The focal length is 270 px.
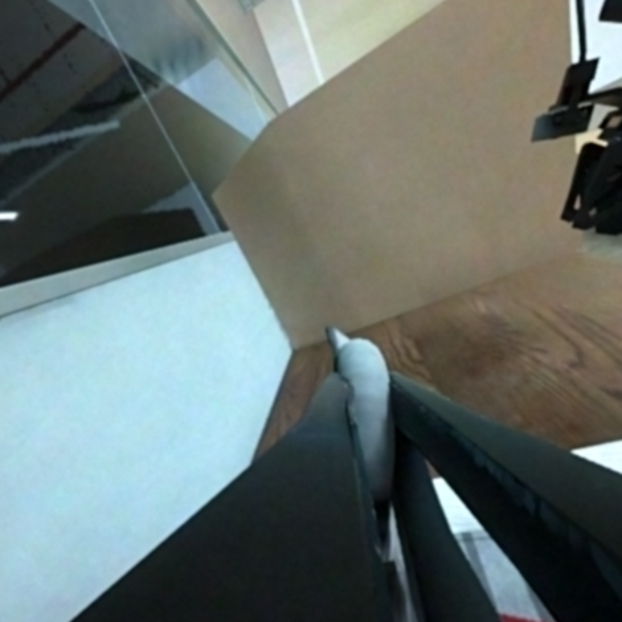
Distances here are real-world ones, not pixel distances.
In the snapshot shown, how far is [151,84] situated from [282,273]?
1.789 feet

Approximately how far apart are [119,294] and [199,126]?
791 millimetres

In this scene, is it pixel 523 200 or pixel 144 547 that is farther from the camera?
pixel 523 200

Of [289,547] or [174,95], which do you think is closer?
[289,547]

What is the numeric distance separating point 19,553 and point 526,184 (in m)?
0.98

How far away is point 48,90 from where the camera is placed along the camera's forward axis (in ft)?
1.49

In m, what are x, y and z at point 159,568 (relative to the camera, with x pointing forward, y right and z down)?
(0.015, -0.009, 0.016)

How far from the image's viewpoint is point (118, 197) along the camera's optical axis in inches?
19.28

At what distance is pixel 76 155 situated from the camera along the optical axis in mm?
448

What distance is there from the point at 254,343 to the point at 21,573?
0.49 m

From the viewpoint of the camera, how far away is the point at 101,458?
26.1cm

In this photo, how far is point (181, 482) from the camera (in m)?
0.33

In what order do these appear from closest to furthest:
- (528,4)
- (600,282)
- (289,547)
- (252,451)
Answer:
1. (289,547)
2. (252,451)
3. (600,282)
4. (528,4)

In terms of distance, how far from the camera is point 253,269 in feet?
2.59

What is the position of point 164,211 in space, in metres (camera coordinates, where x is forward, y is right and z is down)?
(0.593, -0.296, -0.189)

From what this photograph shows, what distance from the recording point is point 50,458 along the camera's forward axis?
229 mm

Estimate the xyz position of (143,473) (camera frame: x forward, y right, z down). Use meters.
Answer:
(0.290, -0.192, 0.193)

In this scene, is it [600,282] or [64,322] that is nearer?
[64,322]

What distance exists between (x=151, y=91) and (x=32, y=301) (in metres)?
0.70

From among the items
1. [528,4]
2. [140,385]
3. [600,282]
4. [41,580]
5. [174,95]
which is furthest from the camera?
[174,95]

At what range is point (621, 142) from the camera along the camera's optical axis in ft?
0.82

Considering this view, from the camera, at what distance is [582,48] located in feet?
0.84

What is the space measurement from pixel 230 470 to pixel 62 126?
579 mm
